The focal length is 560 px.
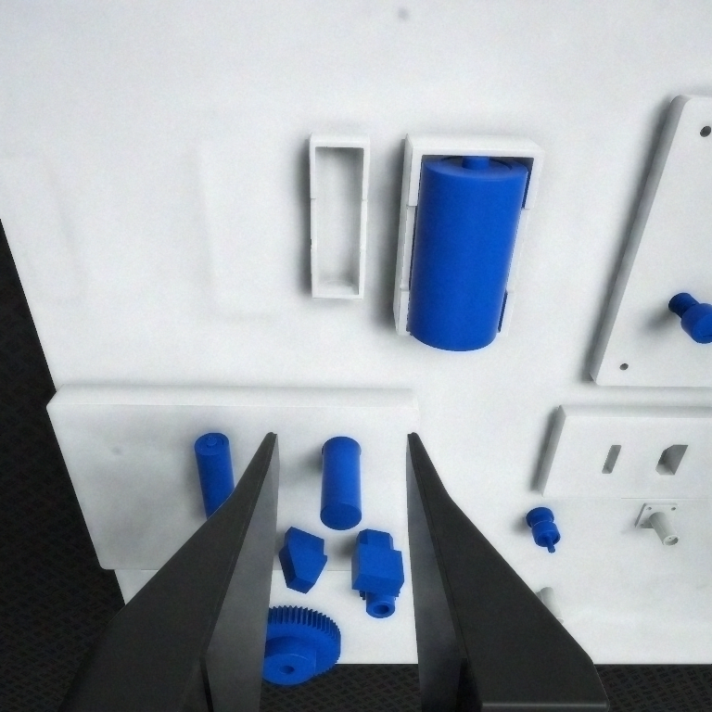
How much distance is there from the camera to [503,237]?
0.564 feet

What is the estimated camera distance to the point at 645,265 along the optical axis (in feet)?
0.662

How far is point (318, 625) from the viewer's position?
32.1 cm

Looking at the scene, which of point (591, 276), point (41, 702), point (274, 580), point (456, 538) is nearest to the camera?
point (456, 538)

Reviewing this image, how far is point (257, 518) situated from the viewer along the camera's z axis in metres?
0.131

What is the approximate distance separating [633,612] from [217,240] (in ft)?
1.041

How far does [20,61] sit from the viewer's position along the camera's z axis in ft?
0.560

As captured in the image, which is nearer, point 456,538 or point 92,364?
point 456,538

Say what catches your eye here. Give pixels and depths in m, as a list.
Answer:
- stepped blue cylinder (544,529): 0.270 m
- short blue cylinder (344,473): 0.219 m
- large blue cylinder (474,196): 0.162 m
- blue block (310,564): 0.253 m

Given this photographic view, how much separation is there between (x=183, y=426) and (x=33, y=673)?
269 millimetres

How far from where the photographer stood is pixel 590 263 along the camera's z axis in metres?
0.210

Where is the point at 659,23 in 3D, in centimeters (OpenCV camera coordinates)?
(9.1, -10.0, 16.8)

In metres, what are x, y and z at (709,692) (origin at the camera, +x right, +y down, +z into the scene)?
(0.252, 0.239, 0.397)

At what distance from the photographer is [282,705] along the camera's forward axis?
39.9 cm

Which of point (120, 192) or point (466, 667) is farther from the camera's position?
point (120, 192)

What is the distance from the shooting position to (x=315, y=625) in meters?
0.318

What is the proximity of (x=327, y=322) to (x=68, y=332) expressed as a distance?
0.104m

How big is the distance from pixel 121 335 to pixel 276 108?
108 mm
